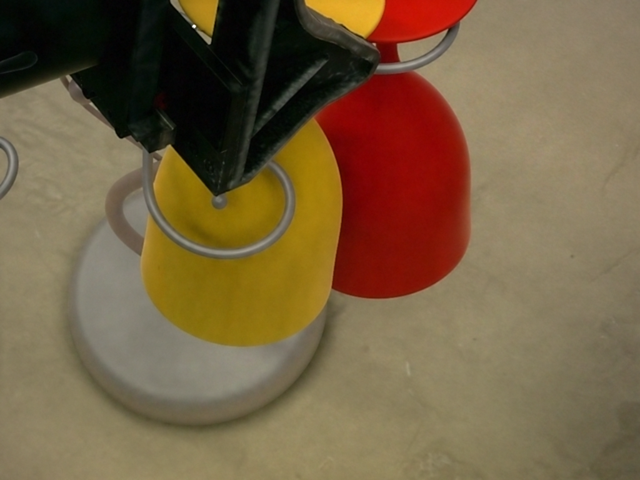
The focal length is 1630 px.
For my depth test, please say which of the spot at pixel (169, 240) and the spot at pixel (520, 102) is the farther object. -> The spot at pixel (520, 102).
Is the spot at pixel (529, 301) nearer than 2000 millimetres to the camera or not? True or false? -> True.
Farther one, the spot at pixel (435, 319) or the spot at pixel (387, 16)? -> The spot at pixel (435, 319).
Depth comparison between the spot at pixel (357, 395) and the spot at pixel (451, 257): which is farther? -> The spot at pixel (357, 395).
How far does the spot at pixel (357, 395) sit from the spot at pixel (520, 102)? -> 216 millimetres.
